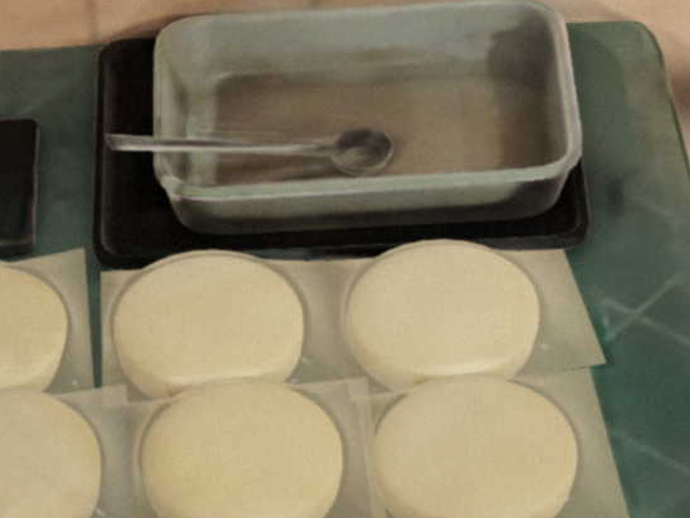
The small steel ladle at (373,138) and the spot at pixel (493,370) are 0.3m apart.
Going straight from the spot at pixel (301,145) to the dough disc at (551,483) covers 0.4m.
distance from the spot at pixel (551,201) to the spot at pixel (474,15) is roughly 0.2m
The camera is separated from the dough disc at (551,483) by 2.2m.
